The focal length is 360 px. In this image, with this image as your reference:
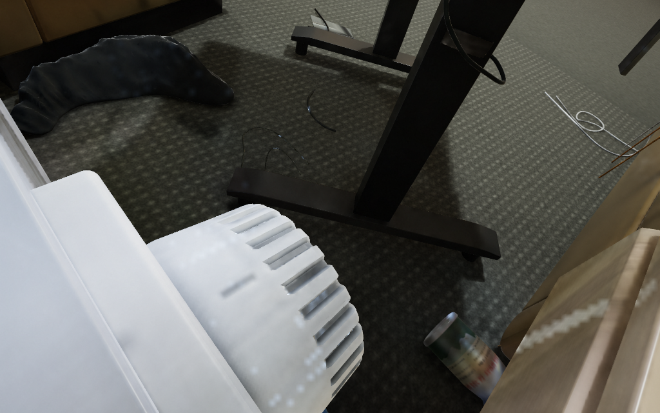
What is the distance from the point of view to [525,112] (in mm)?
1306

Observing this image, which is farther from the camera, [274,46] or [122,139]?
[274,46]

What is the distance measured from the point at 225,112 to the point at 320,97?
0.293 meters

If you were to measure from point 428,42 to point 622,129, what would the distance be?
1.366 metres

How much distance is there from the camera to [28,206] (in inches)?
2.53

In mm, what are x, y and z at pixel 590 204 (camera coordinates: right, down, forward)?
(779, -7, 1072)

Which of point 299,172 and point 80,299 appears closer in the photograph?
point 80,299

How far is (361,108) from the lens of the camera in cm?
111.0

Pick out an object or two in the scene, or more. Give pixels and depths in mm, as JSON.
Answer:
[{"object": "dark cloth", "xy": [133, 55], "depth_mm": 903}]

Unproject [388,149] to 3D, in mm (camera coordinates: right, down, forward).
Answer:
(100, -97, 605)

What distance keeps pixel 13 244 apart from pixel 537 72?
182.7 centimetres

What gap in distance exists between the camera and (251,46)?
118.0 centimetres

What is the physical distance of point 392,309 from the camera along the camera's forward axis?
0.732 meters

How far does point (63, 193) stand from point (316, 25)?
1448mm

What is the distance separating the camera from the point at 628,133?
4.512 feet

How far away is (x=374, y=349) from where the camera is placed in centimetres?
67.6

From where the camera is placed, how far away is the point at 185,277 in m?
0.074

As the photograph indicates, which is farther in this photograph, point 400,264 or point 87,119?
point 87,119
